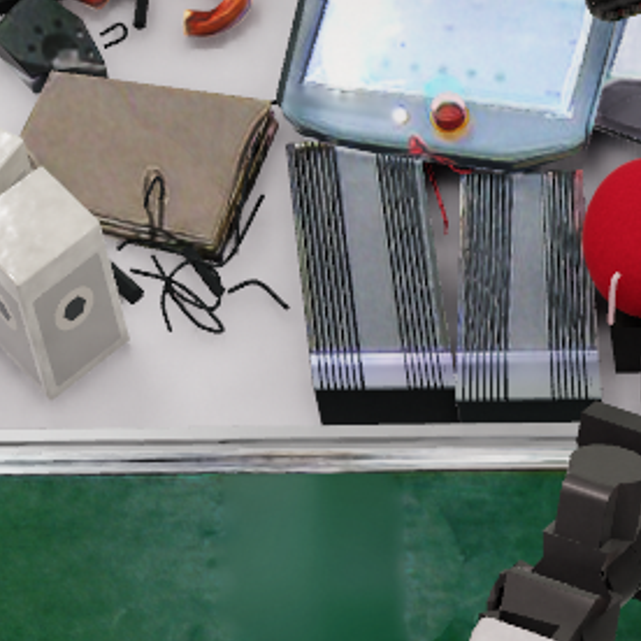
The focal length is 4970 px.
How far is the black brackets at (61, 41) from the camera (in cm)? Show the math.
Real size ~ 8.0 cm
Edge pixels: (22, 81), (83, 19)
Size in pixels = sqrt((83 - 22)**2 + (81 - 19)**2) = 87 px
Distance from the camera = focal length * real size / size in pixels = 4970 * 8.0 / 87 = 457.0 cm
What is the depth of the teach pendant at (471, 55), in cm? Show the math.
Real size ~ 29.0 cm
Edge pixels: (290, 30), (605, 74)
Size in pixels = sqrt((605 - 290)**2 + (74 - 30)**2) = 318 px
Distance from the camera = focal length * real size / size in pixels = 4970 * 29.0 / 318 = 453.2 cm
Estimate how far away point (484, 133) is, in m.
4.366
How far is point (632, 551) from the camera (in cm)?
347.1
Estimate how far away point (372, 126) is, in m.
4.379
